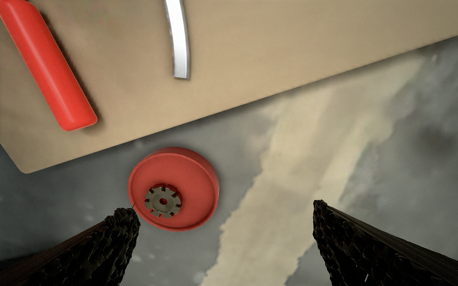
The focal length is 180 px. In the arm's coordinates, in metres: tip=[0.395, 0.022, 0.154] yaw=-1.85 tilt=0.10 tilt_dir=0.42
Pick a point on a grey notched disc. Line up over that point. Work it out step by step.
Grey notched disc: at (160, 190)
Spot straight below the gripper: (230, 150)
Gap right in the picture: about -0.067 m
Gap up in the picture: about -0.032 m
Picture right, in the arm's axes = (cos(yaw), sin(yaw)) = (cos(-1.85), sin(-1.85)) = (-0.276, -0.961)
Picture up, in the arm's axes = (-sin(yaw), cos(yaw)) = (0.961, -0.276)
Move = gap right * picture right + gap up * picture up = -0.067 * (-0.276, -0.961) + (-0.032) * (0.961, -0.276) = (-0.012, 0.073) m
Goal = tip + move = (0.395, 0.022) + (-0.012, 0.073) = (0.383, 0.095) m
Distance to move = sqrt((-0.012)^2 + 0.073^2) = 0.074 m
Lined up to begin with (within 0.02 m)? 0.074 >= 0.02, so no
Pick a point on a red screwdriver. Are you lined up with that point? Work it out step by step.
Red screwdriver: at (53, 69)
Spot straight below the gripper: (230, 150)
Gap right in the picture: about -0.122 m
Gap up in the picture: about 0.077 m
Picture right, in the arm's axes = (cos(yaw), sin(yaw)) = (cos(-1.85), sin(-1.85)) = (-0.276, -0.961)
Picture up, in the arm's axes = (-sin(yaw), cos(yaw)) = (0.961, -0.276)
Move = gap right * picture right + gap up * picture up = -0.122 * (-0.276, -0.961) + 0.077 * (0.961, -0.276) = (0.108, 0.096) m
Goal = tip + move = (0.395, 0.022) + (0.108, 0.096) = (0.503, 0.118) m
Distance to move = sqrt(0.108^2 + 0.096^2) = 0.144 m
Lined up (within 0.02 m)? 0.144 >= 0.02, so no
